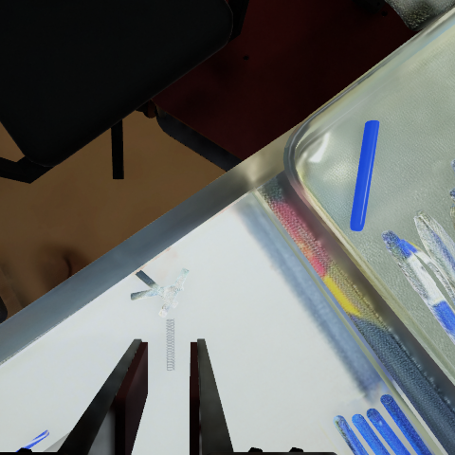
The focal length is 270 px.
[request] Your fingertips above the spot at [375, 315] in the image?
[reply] Nope.
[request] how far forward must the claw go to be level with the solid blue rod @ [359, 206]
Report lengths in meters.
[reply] The solid blue rod @ [359, 206]: 0.015m.
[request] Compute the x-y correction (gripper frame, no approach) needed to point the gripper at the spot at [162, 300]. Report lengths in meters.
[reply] Shift 0.006m left and 0.024m up.
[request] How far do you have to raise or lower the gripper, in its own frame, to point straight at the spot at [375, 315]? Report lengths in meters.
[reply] Move the gripper 0.015m up.
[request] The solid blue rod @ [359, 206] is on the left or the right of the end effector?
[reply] The solid blue rod @ [359, 206]? right.
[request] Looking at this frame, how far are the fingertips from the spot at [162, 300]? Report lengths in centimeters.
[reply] I estimate 3.3cm.
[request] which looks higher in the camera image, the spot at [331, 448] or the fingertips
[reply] In the camera image, the fingertips appear higher than the spot at [331, 448].
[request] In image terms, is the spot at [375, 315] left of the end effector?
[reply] Nope
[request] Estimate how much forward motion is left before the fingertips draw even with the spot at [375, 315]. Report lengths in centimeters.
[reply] 2.6cm.
